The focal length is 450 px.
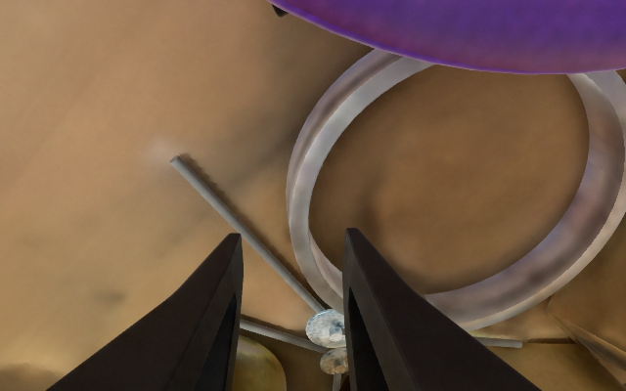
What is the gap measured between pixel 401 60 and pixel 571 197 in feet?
0.270

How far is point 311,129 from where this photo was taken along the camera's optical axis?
4.23 inches

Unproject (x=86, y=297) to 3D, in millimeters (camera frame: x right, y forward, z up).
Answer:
(-70, 138, -32)

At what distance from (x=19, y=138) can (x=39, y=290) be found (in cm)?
5.0

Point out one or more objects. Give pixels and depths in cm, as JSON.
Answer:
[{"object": "candle wick", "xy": [249, 238], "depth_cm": 12.9}]

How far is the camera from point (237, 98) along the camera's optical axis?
0.363 feet

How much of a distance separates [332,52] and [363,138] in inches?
0.98

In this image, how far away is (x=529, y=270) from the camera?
0.146m

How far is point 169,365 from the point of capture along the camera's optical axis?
6.0 cm

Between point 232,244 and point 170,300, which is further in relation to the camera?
point 232,244

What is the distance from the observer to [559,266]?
138mm

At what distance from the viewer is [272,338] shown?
0.515 feet

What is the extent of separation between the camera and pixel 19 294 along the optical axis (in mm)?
134

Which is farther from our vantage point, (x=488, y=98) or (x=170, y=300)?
(x=488, y=98)

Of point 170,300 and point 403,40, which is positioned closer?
point 403,40

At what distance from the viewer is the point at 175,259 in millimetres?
134

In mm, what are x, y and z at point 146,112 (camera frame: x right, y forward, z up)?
(-41, 110, 20)
